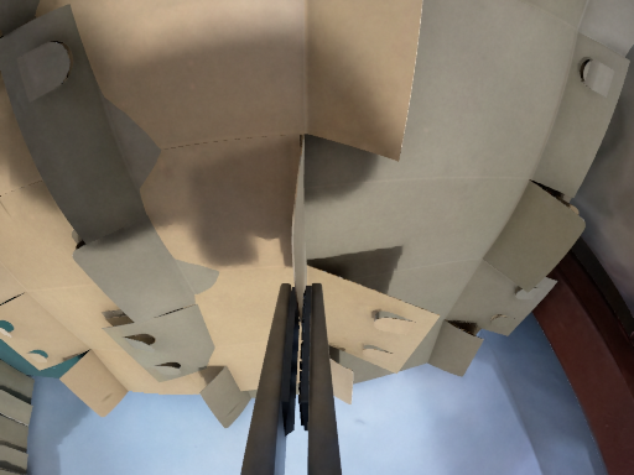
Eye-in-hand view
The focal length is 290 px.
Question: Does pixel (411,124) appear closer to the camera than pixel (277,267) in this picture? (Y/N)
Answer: Y

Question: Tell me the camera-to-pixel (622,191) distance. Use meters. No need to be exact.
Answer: 0.12

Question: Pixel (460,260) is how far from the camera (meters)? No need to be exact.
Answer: 0.23

